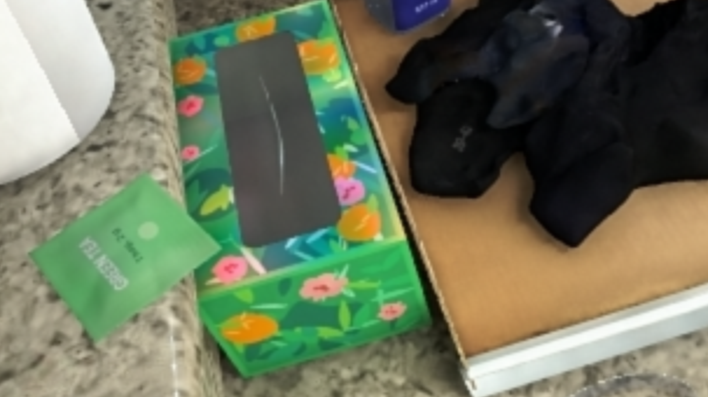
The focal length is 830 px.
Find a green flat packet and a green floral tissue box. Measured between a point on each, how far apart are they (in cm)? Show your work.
Green flat packet: at (80, 265), depth ≈ 42.4 cm
Green floral tissue box: at (316, 218), depth ≈ 45.9 cm
Difference in the image plane ≈ 12.0 cm
Depth difference = 45.9 - 42.4 = 3.5 cm
Distance = sqrt(difference in the image plane^2 + depth difference^2) = sqrt(12.0^2 + 3.5^2) = 12.5 cm
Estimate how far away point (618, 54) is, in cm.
57.1
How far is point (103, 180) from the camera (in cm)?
46.7
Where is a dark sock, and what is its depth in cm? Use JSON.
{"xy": [498, 29], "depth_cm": 60.1}
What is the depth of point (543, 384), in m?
0.470
